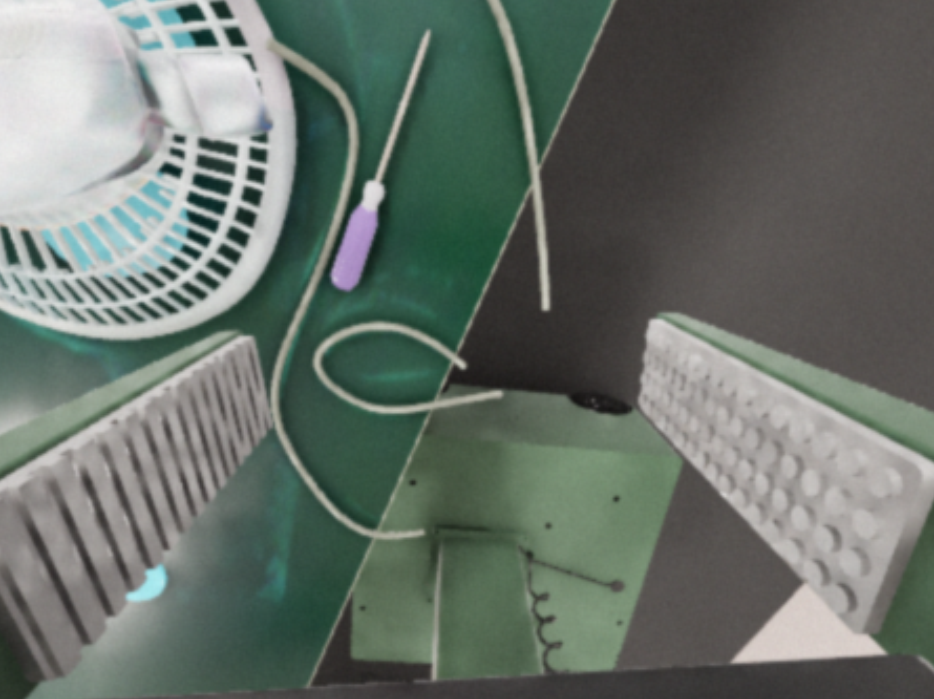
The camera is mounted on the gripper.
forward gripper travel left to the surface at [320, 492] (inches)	7.1
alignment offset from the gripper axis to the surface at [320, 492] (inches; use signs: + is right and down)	[-3.9, 6.1]
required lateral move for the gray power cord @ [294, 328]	left
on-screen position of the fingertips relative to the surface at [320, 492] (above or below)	above
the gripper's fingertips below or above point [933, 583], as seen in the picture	above
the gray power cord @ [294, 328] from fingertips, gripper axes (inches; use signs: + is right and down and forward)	[-3.9, 1.3, 7.0]
